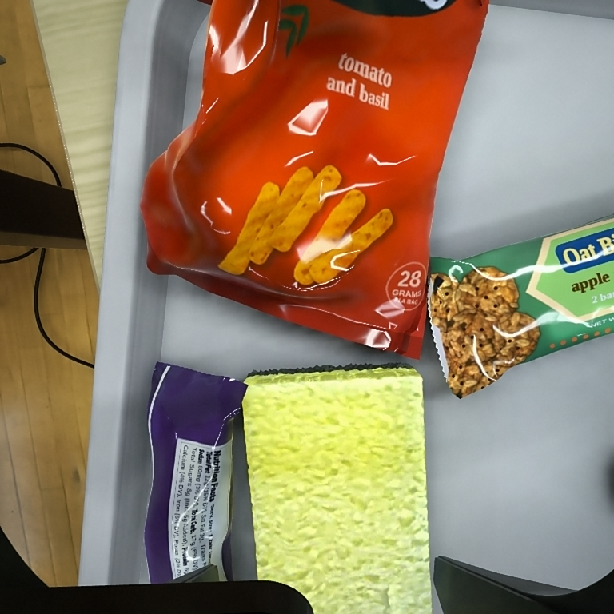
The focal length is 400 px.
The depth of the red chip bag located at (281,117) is 10.8 centimetres.
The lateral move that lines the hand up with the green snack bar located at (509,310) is 6.6 centimetres to the right.
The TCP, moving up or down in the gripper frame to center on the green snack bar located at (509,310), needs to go 8.7 centimetres up.
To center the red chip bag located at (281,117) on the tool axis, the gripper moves 1.3 centimetres to the left and 14.7 centimetres up.
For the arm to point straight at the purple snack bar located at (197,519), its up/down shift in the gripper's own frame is 1.0 centimetres up.
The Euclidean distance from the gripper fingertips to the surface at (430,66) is 17.1 centimetres.
